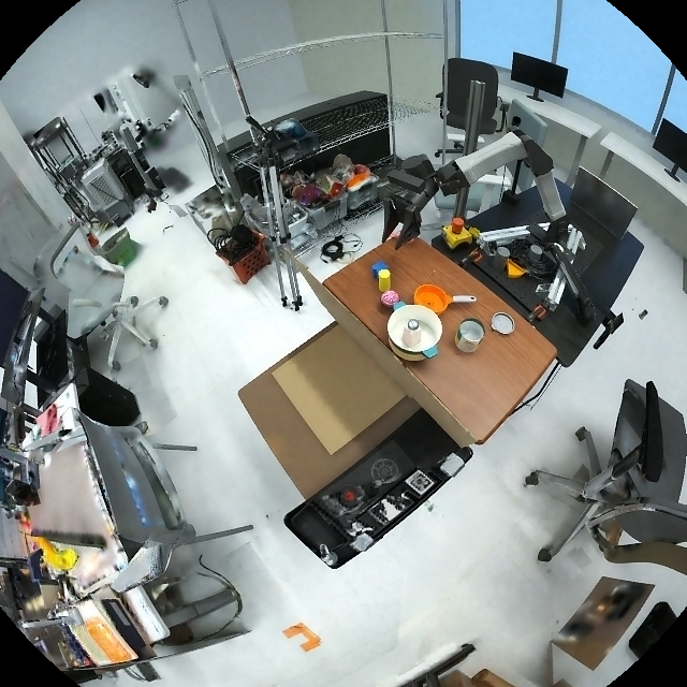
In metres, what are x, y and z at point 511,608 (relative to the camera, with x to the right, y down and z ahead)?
(0.766, 1.206, 0.817)

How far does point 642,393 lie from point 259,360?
1.877 meters

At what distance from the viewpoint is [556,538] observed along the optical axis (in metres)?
0.939

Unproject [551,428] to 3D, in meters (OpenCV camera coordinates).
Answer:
(1.046, 0.430, 1.206)

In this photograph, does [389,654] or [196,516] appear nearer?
[389,654]

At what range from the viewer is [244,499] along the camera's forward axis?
4.106 ft

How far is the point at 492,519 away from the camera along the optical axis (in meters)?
1.063

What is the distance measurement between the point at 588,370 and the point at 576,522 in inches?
34.08

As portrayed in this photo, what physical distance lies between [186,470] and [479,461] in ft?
4.869

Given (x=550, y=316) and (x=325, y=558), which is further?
(x=550, y=316)

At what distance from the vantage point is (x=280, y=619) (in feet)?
3.065

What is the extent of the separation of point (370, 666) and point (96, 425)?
1.534 m

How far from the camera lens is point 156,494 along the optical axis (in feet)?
2.864

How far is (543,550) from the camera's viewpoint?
89.8 centimetres

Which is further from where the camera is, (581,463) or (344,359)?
(581,463)

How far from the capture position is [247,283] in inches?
75.62

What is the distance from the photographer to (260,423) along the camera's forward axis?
789mm
